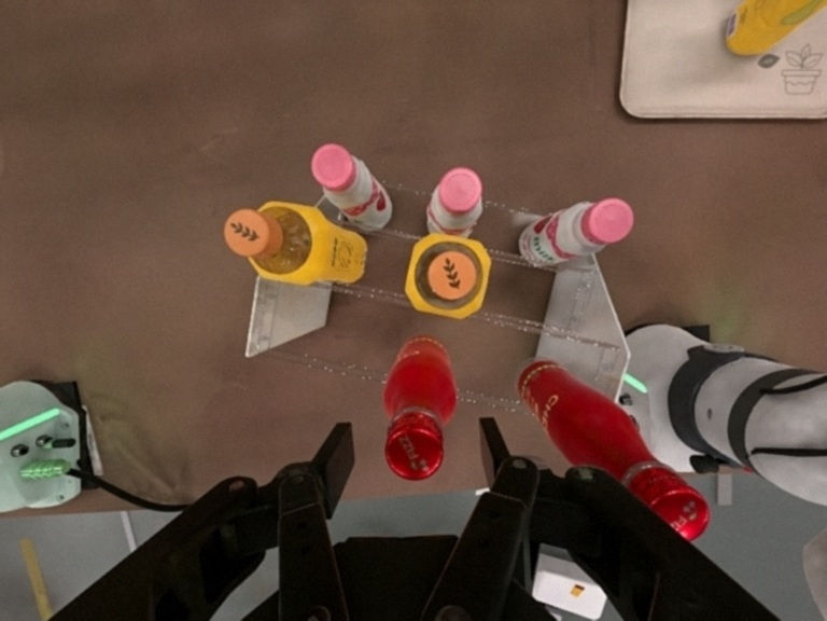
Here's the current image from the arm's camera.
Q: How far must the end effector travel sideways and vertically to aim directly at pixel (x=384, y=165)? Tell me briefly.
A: About 67 millimeters left and 250 millimeters up.
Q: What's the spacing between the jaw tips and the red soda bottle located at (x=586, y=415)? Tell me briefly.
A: Looks like 111 millimeters.
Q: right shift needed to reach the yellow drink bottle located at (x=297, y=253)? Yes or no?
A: no
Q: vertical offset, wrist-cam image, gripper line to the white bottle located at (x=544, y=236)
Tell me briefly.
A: Nudge it 126 millimeters up.
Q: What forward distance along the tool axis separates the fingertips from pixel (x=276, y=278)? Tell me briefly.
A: 94 millimeters from the fingertips.
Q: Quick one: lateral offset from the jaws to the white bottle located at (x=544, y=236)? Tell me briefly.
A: For the white bottle located at (x=544, y=236): 142 millimeters right.
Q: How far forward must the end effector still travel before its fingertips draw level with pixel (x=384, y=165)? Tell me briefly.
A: About 358 millimeters along the axis.
